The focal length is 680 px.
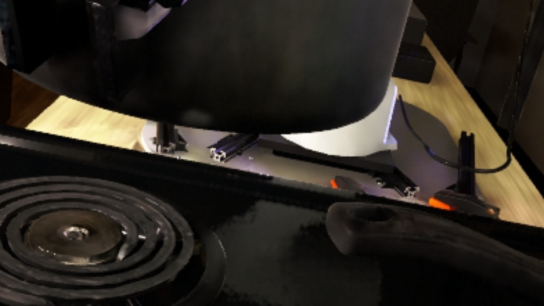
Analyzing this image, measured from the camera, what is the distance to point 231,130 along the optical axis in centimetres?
25.7

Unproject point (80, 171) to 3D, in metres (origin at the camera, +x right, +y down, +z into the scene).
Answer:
(-0.144, 0.014, 0.520)

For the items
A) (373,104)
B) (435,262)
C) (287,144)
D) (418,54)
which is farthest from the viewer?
(418,54)

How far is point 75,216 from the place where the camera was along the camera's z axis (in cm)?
43.4

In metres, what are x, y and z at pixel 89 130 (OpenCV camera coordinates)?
(-0.219, -0.027, 0.826)

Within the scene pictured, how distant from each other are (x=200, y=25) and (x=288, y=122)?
0.05 meters

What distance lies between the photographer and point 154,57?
238mm

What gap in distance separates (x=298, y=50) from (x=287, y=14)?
0.047ft

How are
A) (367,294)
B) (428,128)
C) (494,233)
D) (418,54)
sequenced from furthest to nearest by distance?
(418,54) > (428,128) > (494,233) > (367,294)

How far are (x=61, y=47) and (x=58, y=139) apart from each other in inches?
12.37

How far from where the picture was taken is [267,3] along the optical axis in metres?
0.23

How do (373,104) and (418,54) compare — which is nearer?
(373,104)

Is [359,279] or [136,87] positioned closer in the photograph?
[136,87]

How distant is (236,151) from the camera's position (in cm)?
83.5

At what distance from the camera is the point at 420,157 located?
3.095 feet

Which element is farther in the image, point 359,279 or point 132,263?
point 359,279

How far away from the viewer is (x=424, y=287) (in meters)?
0.46

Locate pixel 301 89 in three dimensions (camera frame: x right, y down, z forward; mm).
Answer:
(11, -24, 254)

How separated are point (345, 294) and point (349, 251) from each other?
0.460 ft

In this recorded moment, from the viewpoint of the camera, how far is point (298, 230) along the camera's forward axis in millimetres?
499

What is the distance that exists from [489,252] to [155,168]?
0.959 ft

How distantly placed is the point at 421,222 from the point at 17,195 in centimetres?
26.6

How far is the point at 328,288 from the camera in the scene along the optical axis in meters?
0.44
